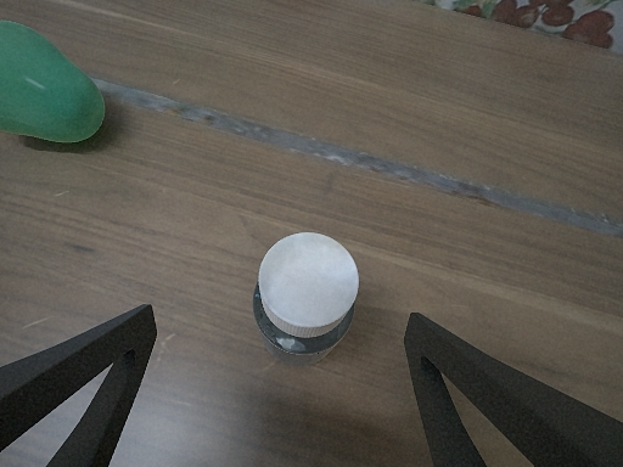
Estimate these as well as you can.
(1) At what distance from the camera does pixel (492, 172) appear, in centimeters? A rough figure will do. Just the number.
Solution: 26
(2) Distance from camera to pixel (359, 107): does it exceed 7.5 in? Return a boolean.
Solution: True
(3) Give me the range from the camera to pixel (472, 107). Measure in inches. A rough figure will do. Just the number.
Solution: 12
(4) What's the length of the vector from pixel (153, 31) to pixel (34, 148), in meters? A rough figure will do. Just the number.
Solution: 0.17
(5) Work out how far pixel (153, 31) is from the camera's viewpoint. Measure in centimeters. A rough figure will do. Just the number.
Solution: 31
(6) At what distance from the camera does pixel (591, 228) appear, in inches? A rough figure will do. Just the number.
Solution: 9
